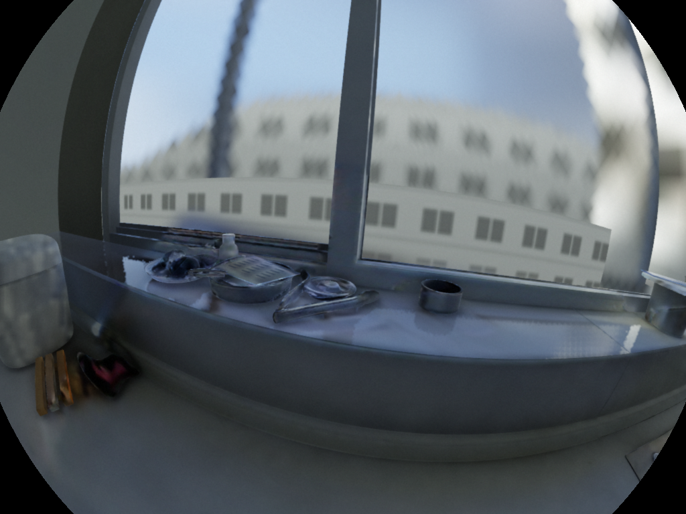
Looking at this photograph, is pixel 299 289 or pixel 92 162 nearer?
pixel 299 289

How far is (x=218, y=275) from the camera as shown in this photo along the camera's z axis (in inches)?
12.24

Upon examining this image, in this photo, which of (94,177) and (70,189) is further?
(70,189)

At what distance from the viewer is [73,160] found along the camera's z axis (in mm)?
538

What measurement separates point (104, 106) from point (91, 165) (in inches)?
7.89

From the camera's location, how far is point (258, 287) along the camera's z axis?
0.304m

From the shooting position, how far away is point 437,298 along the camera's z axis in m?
0.327

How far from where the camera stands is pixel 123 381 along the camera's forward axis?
278mm

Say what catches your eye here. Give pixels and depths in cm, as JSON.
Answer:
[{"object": "small round lid", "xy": [335, 286], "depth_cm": 36.8}, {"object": "small grey cup", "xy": [450, 298], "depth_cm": 32.3}, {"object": "grey grater", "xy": [258, 273], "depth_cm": 33.1}]

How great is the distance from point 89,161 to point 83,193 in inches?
4.60

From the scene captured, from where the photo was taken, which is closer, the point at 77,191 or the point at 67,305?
the point at 67,305

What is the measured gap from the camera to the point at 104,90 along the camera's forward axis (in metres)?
0.449

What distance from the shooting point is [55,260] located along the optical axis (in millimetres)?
281

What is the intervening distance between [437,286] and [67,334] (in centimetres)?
75.7

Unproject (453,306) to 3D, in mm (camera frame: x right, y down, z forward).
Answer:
(152, 68, 327)

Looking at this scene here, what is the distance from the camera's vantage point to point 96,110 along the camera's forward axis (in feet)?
1.541

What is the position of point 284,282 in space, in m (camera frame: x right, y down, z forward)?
(-0.077, 0.033, 0.332)

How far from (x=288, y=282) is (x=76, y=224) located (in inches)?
38.30
